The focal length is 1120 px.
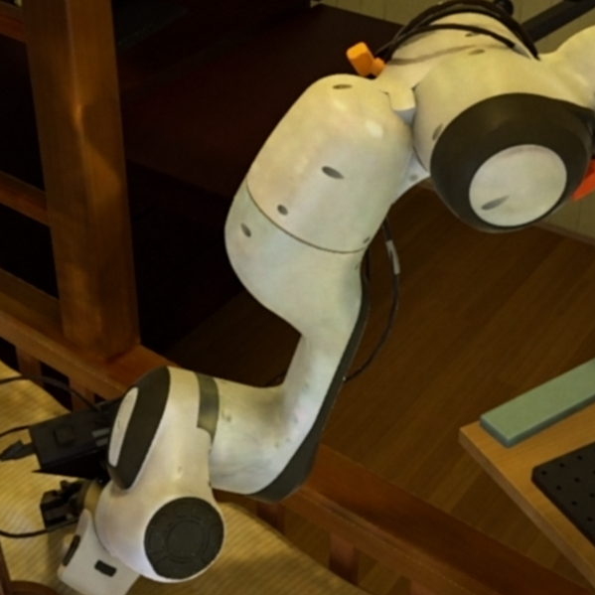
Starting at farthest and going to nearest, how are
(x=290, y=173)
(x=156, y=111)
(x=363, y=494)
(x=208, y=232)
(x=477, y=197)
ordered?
(x=208, y=232)
(x=156, y=111)
(x=363, y=494)
(x=290, y=173)
(x=477, y=197)

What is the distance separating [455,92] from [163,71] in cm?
158.4

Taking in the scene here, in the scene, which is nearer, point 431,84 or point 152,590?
point 431,84

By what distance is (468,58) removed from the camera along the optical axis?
2.613 feet

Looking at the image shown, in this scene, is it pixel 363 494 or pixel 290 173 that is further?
pixel 363 494

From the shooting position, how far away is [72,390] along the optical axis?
3.538 feet

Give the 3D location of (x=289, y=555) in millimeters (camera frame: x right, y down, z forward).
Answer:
(-9, 271, 1205)

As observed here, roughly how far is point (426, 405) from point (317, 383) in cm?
167.8

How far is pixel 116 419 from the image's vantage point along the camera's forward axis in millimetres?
1017

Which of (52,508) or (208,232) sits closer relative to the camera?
(52,508)

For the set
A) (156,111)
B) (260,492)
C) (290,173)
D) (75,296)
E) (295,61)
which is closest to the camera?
(290,173)

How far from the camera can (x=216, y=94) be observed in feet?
7.188

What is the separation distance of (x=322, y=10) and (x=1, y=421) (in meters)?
1.505

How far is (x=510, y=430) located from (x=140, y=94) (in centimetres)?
122.8

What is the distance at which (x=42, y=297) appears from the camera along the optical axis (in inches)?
54.97

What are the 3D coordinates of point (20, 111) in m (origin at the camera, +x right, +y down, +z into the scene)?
(-0.530, -0.355, 2.124)

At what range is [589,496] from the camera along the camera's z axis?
48.67 inches

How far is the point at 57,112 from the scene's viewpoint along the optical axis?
1.131m

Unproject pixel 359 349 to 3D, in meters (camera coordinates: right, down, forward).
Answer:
(0.151, 0.126, 2.778)

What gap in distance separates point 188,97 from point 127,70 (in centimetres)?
18.6

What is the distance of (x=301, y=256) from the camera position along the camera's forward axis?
842mm

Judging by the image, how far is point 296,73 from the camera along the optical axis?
227.6 centimetres

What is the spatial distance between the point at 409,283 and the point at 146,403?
207.8 centimetres
